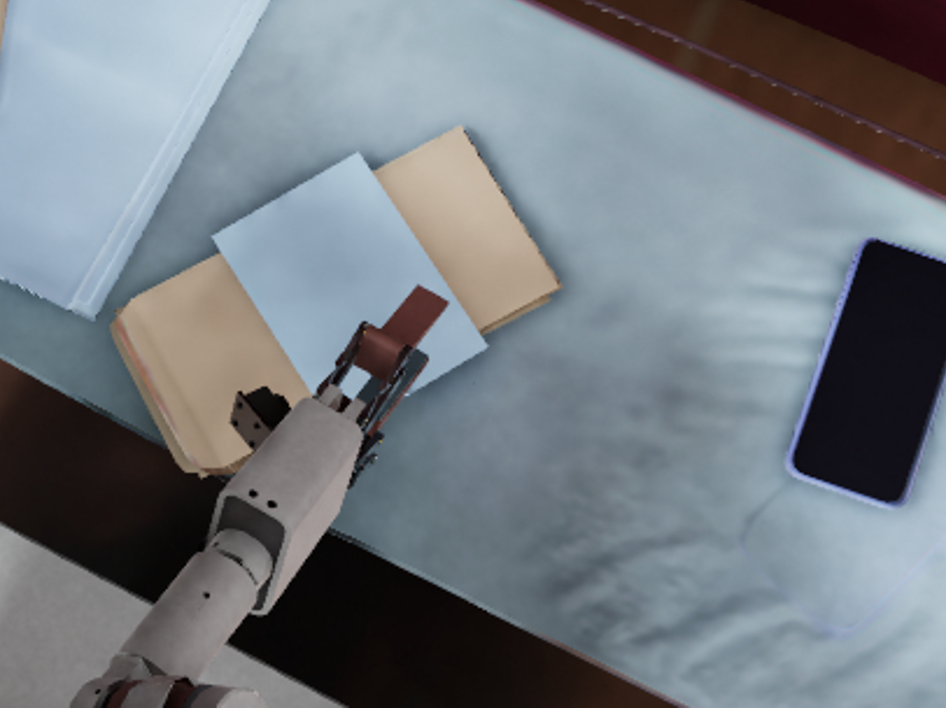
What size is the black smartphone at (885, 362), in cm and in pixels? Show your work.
Physical size ≈ 16.2 cm
Endpoints: (842, 493), (922, 252)
Size in the image = √((922 − 842)² + (493 − 252)²) = 254 px
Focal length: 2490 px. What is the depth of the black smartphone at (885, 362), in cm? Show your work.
Distance from the camera = focal length × physical size / size in the image = 2490 × 16.2 / 254 = 158.8 cm
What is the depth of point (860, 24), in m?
2.029
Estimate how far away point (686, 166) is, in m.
1.565
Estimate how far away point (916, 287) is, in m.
1.527
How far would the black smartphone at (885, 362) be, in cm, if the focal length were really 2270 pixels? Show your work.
Distance from the camera = focal length × physical size / size in the image = 2270 × 16.2 / 254 = 144.8 cm
